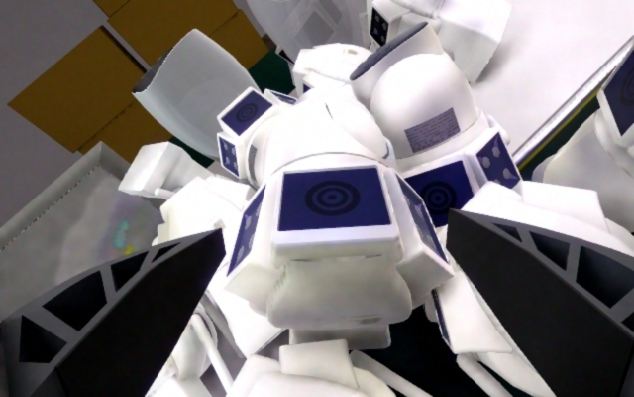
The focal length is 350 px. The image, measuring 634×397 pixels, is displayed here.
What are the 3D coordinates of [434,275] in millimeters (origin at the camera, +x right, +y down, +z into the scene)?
(56, 37, 167)

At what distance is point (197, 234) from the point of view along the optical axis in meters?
0.117

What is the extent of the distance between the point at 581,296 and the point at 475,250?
0.132 feet

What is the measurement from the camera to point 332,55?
1.325 feet

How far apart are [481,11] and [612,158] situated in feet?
0.909

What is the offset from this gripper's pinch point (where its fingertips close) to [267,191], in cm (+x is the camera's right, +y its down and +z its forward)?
(-3.1, -1.7, 5.1)

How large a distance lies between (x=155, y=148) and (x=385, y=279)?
382 millimetres

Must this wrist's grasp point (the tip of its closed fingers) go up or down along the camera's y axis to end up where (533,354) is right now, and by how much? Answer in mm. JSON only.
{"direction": "down", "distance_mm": 24}

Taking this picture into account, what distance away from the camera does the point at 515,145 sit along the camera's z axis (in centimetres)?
36.4

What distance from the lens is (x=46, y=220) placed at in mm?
524

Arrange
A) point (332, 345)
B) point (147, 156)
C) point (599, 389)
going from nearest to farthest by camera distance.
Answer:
point (599, 389), point (332, 345), point (147, 156)

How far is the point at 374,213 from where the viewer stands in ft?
0.499

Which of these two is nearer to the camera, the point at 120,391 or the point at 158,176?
the point at 120,391

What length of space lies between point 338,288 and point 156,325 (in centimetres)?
8.3

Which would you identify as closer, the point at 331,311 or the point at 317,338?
the point at 331,311

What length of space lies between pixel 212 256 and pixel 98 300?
0.118 ft

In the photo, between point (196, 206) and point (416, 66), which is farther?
point (196, 206)

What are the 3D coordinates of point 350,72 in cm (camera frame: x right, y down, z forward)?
(3.7, -13.9, 38.6)

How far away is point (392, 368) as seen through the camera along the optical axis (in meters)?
0.313

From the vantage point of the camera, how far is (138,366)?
8.0 centimetres

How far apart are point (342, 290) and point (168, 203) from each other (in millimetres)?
256

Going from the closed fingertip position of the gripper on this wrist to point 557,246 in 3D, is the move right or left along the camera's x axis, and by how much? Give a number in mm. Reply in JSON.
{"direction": "right", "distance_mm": 55}

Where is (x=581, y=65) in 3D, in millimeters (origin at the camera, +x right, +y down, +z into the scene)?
(292, -147, 386)

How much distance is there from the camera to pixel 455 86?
0.790 ft

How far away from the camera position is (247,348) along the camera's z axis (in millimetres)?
305

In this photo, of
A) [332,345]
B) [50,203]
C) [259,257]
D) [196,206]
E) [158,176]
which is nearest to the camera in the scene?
[259,257]

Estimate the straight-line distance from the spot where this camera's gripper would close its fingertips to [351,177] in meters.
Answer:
0.056
